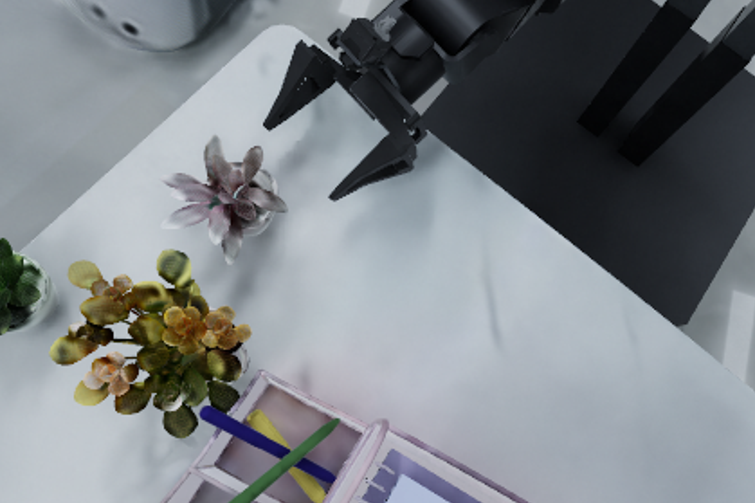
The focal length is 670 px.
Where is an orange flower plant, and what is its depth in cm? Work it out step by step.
Position in the image: (181, 341)
Endpoints: (130, 414), (177, 250)
Apparent size = √((177 − 130)² + (414 − 250)²) = 171 px
True size ≈ 11.7 cm
Distance from the camera = focal length × true size ÷ apparent size = 670 × 11.7 ÷ 171 = 45.8 cm
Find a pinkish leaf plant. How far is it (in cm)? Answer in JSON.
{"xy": [235, 211], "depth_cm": 53.3}
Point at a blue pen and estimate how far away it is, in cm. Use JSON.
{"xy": [260, 442], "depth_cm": 48.4}
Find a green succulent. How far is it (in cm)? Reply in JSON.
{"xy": [27, 294], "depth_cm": 49.1}
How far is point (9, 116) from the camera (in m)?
1.315
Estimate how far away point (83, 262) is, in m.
0.469
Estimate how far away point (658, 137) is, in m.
1.167
